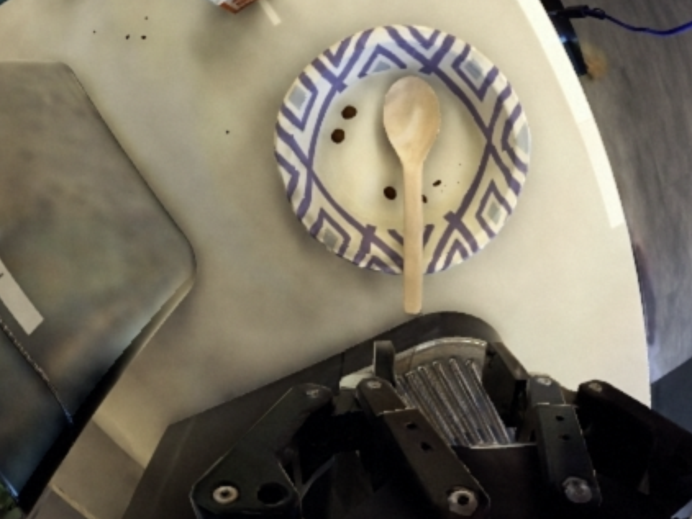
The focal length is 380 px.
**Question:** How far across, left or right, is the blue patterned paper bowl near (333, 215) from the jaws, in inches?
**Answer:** left: 2.0 inches

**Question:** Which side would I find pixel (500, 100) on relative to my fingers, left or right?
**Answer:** right

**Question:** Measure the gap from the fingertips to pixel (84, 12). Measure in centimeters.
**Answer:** about 35.3 centimeters

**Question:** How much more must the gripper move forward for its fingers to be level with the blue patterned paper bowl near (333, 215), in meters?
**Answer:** about 0.089 meters

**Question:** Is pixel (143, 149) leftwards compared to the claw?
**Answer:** yes

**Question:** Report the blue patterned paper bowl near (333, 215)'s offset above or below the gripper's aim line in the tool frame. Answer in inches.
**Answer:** up: 2.3 inches

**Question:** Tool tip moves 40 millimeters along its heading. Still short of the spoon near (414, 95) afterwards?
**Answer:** yes

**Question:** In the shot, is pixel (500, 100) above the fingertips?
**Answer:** yes

